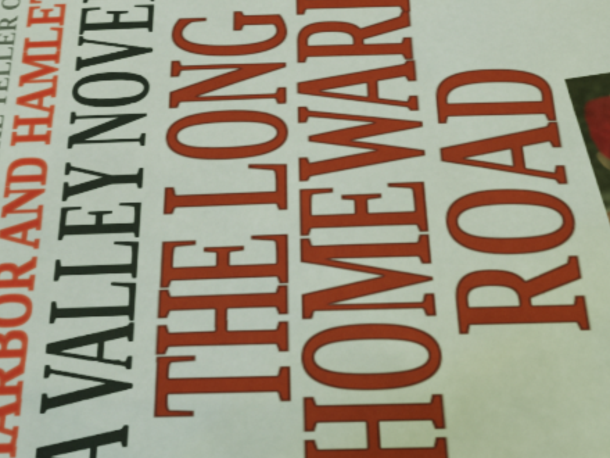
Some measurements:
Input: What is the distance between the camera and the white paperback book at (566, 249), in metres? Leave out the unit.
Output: 0.124
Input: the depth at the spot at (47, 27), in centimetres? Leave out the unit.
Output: 14.0
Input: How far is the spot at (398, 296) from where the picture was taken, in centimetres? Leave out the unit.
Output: 12.0
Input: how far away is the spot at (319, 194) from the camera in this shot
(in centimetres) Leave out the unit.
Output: 12.7
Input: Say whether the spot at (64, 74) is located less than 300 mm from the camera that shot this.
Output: yes
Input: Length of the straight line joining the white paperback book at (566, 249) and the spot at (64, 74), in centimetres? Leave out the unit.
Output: 9.4
